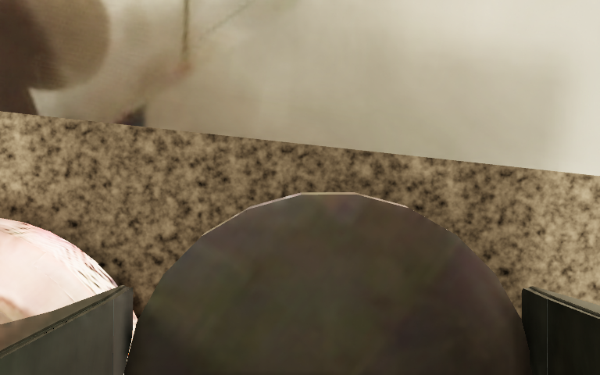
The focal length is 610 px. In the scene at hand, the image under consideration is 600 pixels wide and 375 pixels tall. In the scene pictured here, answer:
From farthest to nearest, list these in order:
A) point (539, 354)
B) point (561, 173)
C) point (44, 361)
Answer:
point (561, 173), point (539, 354), point (44, 361)

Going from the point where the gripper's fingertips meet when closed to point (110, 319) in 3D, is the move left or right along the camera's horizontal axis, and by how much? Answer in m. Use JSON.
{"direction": "left", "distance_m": 0.044}

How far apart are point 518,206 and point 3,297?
0.14 meters

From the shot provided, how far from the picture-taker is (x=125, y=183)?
0.18 meters

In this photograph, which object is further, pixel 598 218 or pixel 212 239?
pixel 598 218

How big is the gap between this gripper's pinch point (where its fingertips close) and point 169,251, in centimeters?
6.5

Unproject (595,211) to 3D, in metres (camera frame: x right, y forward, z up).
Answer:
(0.086, 0.176, -0.007)

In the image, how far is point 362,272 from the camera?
12.9cm

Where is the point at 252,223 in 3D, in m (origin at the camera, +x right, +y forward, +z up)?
(-0.010, 0.129, -0.008)

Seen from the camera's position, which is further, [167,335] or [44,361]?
[167,335]

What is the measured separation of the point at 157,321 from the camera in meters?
0.13

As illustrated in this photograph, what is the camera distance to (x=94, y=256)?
0.18 m

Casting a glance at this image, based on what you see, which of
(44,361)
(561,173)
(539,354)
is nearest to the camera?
(44,361)

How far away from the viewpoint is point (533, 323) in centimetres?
12.9

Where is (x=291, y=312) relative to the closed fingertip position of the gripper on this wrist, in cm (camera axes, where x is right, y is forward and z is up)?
(-0.8, -0.7, 1.0)

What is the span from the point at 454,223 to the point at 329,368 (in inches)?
2.66

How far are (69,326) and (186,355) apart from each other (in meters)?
0.04

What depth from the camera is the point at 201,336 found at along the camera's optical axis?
0.427 ft

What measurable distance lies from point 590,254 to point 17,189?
16.9 centimetres

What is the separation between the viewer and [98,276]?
0.566ft

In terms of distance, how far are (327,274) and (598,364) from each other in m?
0.05

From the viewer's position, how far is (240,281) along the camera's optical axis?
12.9 cm

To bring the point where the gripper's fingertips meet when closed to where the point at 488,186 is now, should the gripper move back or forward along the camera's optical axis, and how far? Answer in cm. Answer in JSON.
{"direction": "forward", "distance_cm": 4.0}

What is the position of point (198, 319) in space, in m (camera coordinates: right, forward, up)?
(-0.022, 0.130, -0.028)

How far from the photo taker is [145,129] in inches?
7.00

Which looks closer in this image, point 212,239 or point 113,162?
point 212,239

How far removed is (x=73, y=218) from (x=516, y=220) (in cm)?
13.0
